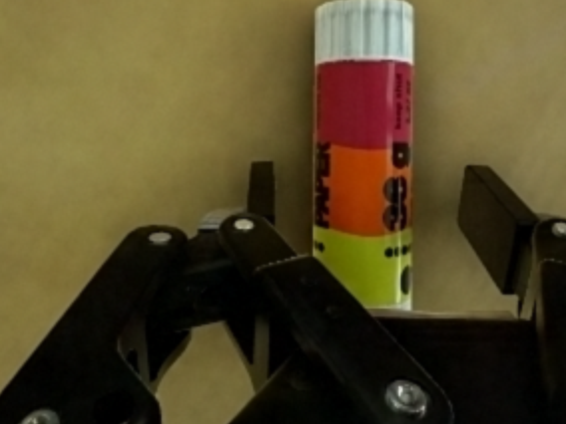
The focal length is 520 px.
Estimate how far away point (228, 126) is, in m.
0.173
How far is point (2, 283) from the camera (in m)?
0.170
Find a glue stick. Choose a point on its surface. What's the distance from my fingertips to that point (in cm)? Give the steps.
Where the fingertips would meet: pixel (364, 185), depth ≈ 17.0 cm
Glue stick: pixel (367, 142), depth ≈ 14.5 cm
Forward = object depth − fingertip depth = 14.5 − 17.0 = -2.5 cm
Right of the fingertips ≈ -0.3 cm
Down from the fingertips ≈ -1.4 cm
Straight-line distance = √(forward² + right² + down²) = √((-2.5)² + (-0.3)² + (-1.4)²) = 2.9 cm
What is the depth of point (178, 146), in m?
0.172
